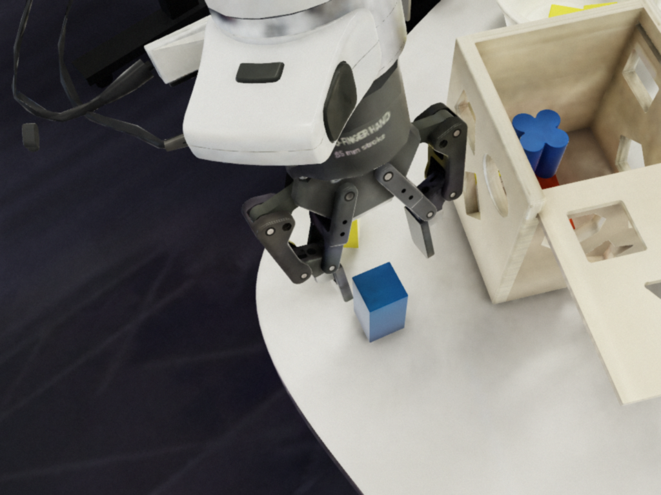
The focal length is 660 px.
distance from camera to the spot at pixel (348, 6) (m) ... 0.275
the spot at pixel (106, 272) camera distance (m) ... 1.401
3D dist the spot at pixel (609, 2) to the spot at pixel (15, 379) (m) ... 1.209
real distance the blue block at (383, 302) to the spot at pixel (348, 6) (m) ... 0.225
